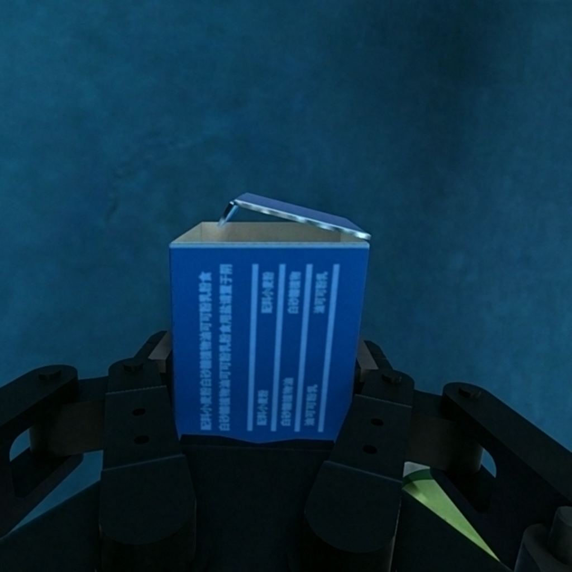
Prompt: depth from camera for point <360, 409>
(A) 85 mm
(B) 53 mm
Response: (A) 85 mm

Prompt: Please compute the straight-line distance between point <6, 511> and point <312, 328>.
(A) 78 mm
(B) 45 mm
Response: (A) 78 mm

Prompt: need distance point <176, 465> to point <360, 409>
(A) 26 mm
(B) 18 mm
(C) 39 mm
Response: (C) 39 mm

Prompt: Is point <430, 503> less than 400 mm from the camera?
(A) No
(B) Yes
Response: (B) Yes

